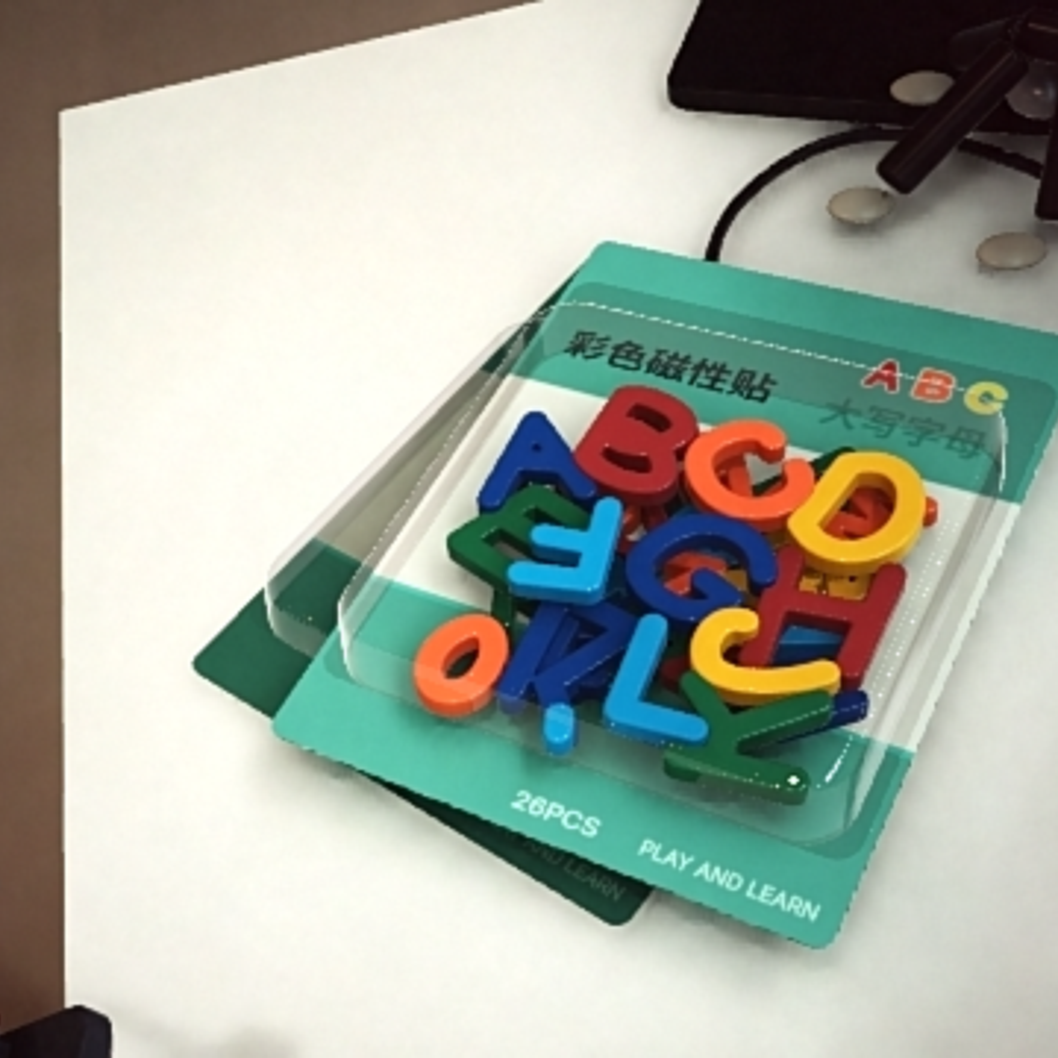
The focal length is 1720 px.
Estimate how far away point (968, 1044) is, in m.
0.348
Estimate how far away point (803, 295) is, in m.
0.468
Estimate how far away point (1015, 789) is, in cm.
38.4
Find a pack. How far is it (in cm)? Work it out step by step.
Location: (630, 480)
Opposite edges: (450, 440), (954, 657)
Size in pixels = √((954 - 450)² + (657 - 440)²) = 549 px
Actual size ≈ 12.7 cm
Depth = focal length × actual size / size in pixels = 1720 × 12.7 / 549 = 39.8 cm
